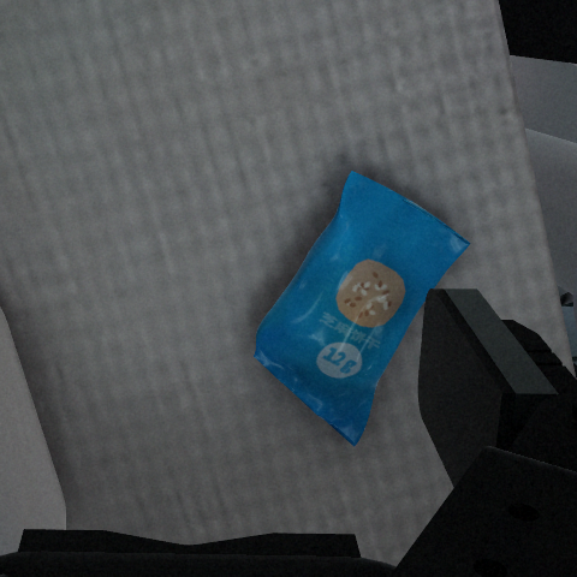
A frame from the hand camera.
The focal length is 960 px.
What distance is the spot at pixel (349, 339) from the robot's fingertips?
The spot at pixel (349, 339) is located 217 millimetres from the end effector's fingertips.
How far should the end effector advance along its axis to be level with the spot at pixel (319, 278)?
Depth-wise, along the approach, the spot at pixel (319, 278) lies in front of the fingers by 196 millimetres.
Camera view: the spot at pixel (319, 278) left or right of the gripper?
Relative to my fingers, the spot at pixel (319, 278) is on my right.
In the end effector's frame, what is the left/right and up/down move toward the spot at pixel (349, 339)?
To line the gripper up with the spot at pixel (349, 339) in its own frame, it should move 60 millimetres right and 87 millimetres down.
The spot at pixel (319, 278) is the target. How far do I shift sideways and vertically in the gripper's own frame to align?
To center the spot at pixel (319, 278) on the tool axis, the gripper moves 49 millimetres right and 64 millimetres down.
